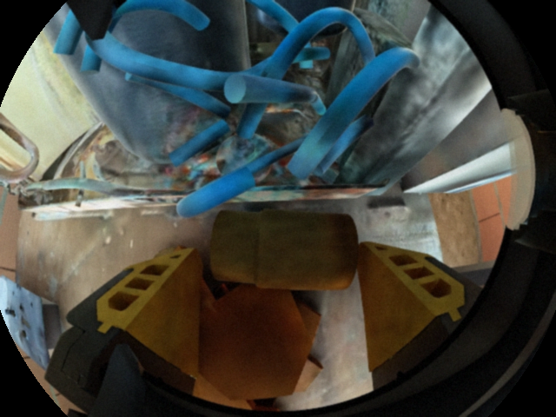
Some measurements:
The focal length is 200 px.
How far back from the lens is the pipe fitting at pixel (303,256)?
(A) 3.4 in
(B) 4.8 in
A
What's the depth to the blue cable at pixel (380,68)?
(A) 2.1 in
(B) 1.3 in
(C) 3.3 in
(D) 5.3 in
B
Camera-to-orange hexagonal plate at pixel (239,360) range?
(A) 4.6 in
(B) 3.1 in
B
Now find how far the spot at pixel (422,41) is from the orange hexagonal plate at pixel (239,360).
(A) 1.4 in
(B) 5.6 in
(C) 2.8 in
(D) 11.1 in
B
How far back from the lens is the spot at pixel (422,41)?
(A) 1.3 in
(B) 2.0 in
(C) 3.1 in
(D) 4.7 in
A
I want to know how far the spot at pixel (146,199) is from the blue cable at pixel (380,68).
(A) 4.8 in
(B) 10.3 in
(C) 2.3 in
A
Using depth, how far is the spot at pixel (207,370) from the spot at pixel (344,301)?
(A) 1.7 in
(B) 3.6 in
B
